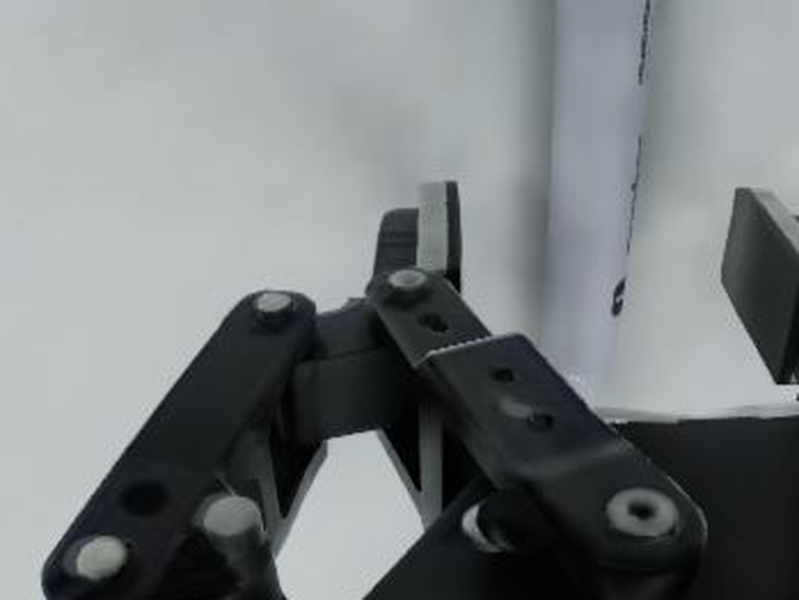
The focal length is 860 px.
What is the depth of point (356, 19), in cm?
15.8
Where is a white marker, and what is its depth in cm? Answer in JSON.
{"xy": [603, 42], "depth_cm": 14.3}
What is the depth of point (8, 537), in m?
0.228
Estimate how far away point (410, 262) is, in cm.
13.8
